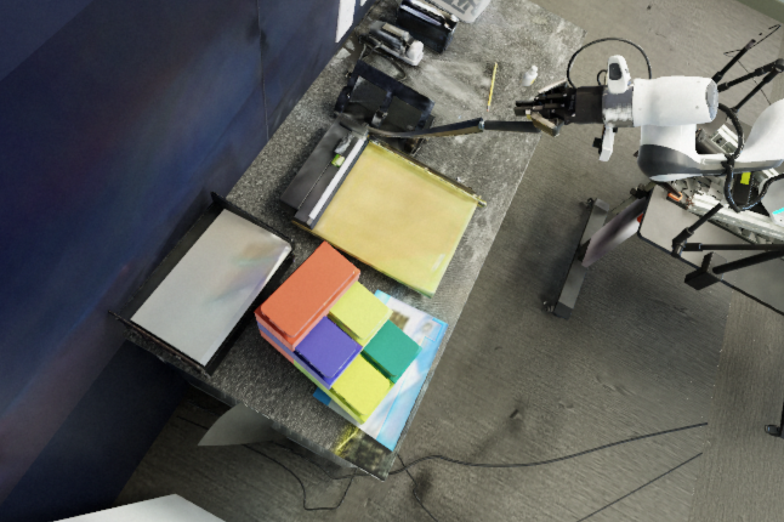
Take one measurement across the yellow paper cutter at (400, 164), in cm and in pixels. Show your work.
Physical span ≈ 41.9 cm
Edges: (333, 121), (473, 212)
Span in pixels = √((473 - 333)² + (212 - 121)²) = 167 px
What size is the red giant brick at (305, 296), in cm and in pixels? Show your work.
Physical span ≈ 19.5 cm
Edges: (272, 333), (342, 256)
Span in pixels = √((342 - 272)² + (333 - 256)²) = 104 px
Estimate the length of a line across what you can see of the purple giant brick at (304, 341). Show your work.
Physical span ≈ 11.4 cm
Edges: (291, 357), (328, 316)
Span in pixels = √((328 - 291)² + (357 - 316)²) = 55 px
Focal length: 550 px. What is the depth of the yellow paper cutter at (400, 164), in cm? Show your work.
Depth = focal length × physical span / span in pixels = 550 × 41.9 / 167 = 138.0 cm
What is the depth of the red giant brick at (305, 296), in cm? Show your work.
Depth = focal length × physical span / span in pixels = 550 × 19.5 / 104 = 103.1 cm
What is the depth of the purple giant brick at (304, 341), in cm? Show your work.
Depth = focal length × physical span / span in pixels = 550 × 11.4 / 55 = 114.0 cm
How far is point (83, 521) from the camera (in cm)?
94.0
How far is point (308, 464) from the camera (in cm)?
188.2
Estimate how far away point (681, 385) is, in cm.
227.8
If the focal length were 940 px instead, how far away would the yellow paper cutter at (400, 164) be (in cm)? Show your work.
Depth = focal length × physical span / span in pixels = 940 × 41.9 / 167 = 235.8 cm
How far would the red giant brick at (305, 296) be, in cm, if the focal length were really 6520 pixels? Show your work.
Depth = focal length × physical span / span in pixels = 6520 × 19.5 / 104 = 1222.5 cm
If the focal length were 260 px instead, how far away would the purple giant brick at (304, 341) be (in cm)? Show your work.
Depth = focal length × physical span / span in pixels = 260 × 11.4 / 55 = 53.9 cm
